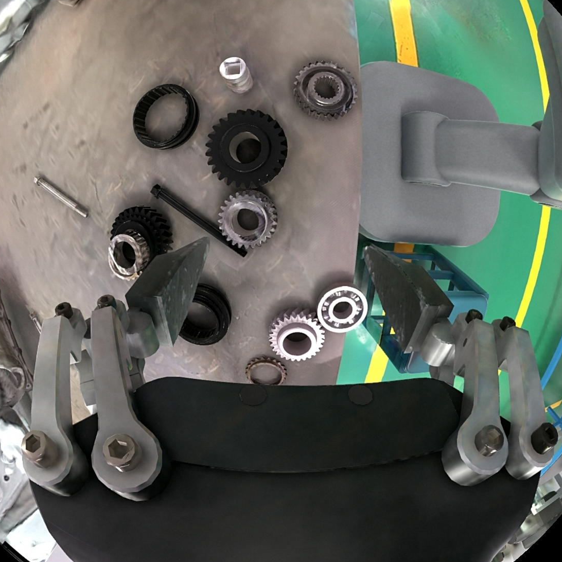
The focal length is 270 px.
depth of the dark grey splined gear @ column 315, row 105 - 0.198 m
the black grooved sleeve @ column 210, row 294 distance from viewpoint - 0.253 m
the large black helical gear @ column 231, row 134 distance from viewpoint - 0.192 m
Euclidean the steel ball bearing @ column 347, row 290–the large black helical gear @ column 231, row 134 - 0.178 m
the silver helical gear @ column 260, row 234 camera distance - 0.222 m
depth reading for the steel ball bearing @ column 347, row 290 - 0.254 m
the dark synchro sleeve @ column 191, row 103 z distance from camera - 0.193 m
